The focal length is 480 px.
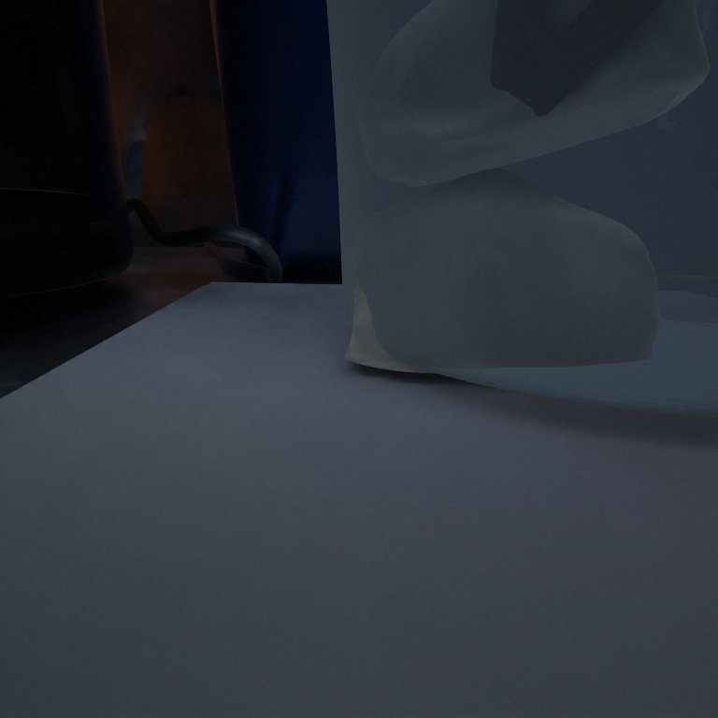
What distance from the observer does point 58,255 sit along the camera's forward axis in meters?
0.19

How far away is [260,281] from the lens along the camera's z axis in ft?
1.06

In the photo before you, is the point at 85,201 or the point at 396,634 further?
the point at 85,201

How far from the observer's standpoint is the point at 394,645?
0.04 meters

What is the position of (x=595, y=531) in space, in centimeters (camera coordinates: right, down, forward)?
(3.0, 2.2, 6.1)

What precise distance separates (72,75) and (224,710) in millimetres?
222

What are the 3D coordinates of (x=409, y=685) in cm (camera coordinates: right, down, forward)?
(0.4, 2.7, 4.0)

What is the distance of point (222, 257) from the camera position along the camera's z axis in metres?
0.42

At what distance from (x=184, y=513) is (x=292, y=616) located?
0.075ft

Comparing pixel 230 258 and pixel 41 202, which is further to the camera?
pixel 230 258

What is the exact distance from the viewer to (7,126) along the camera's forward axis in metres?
0.15

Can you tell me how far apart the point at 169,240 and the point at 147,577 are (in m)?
0.25

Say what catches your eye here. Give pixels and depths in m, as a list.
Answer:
- black cable (215, 230): 0.248 m

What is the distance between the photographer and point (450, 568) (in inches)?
2.11

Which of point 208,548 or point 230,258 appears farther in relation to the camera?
point 230,258

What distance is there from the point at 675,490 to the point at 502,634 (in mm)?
43

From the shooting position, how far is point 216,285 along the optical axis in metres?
0.25

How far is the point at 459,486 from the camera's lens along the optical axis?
0.07 meters
